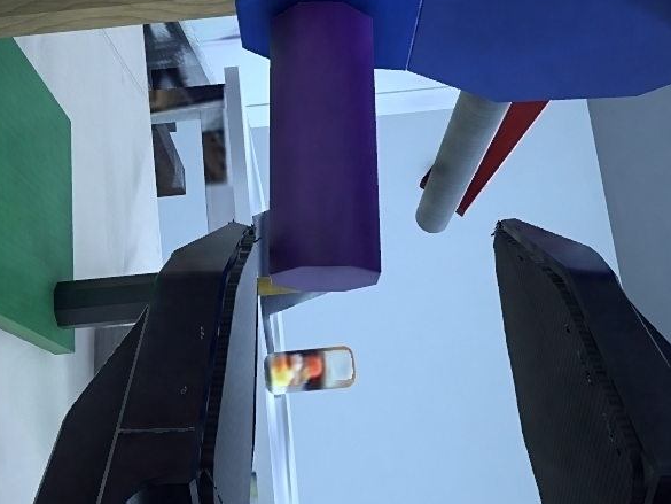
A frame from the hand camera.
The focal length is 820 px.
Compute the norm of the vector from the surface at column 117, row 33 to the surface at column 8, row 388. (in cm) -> 32.8
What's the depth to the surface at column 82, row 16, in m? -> 0.211
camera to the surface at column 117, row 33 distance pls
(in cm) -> 54.9
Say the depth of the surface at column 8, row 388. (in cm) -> 28.8
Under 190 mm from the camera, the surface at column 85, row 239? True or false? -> False.
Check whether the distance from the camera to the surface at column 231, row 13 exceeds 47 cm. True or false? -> False.
